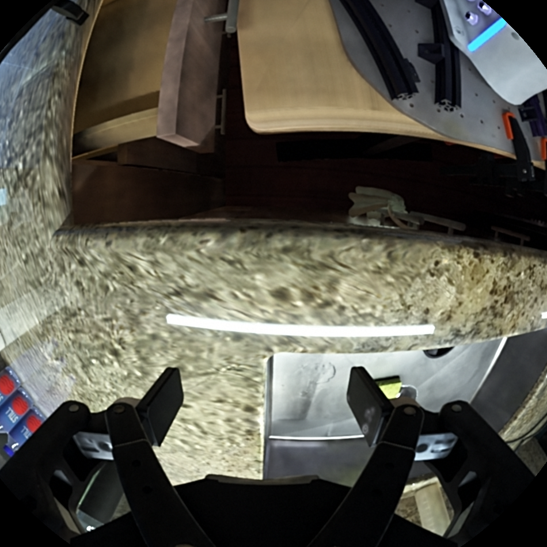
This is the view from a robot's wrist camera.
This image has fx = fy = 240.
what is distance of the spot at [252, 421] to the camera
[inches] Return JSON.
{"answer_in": 8.0}
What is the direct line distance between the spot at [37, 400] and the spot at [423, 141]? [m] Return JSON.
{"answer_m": 1.634}
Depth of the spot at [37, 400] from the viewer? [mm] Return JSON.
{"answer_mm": 298}
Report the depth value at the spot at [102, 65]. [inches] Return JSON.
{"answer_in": 7.6}
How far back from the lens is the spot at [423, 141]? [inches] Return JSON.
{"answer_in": 31.9}
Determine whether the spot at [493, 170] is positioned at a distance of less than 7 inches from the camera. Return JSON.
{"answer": false}
